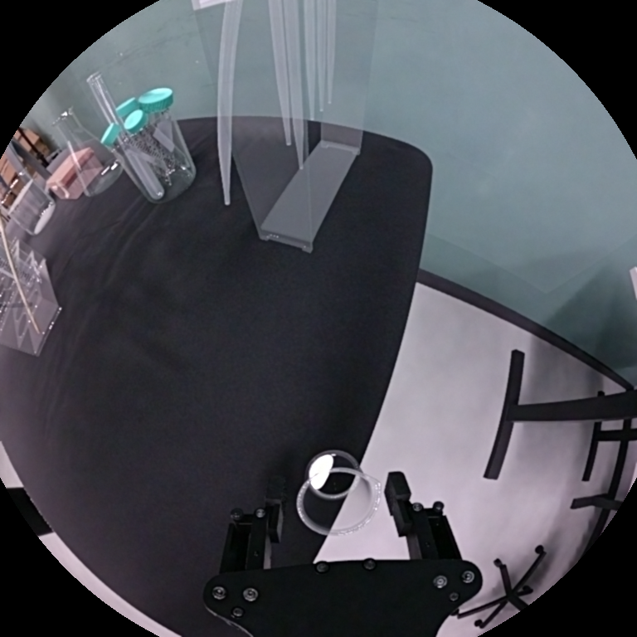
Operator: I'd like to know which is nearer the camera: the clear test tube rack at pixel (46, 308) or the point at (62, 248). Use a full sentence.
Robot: The clear test tube rack at pixel (46, 308) and the point at (62, 248) differ in depth, and the closer of them is the clear test tube rack at pixel (46, 308).
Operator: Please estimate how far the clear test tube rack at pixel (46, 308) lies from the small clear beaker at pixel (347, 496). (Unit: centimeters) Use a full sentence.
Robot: Going straight from the clear test tube rack at pixel (46, 308) to the small clear beaker at pixel (347, 496) covers 34.9 cm.
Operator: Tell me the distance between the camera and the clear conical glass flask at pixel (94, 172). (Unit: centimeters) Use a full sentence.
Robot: In this image, the depth of the clear conical glass flask at pixel (94, 172) is roughly 19.7 cm.
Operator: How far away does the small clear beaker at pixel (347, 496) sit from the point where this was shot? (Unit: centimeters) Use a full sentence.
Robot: Relative to the camera, the small clear beaker at pixel (347, 496) sits at a depth of 12.7 cm.
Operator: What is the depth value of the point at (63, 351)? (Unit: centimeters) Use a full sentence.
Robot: Relative to the camera, the point at (63, 351) sits at a depth of 15.9 cm.
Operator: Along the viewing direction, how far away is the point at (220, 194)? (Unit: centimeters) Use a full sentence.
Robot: Seen from the camera, the point at (220, 194) lies at a depth of 21.2 cm.
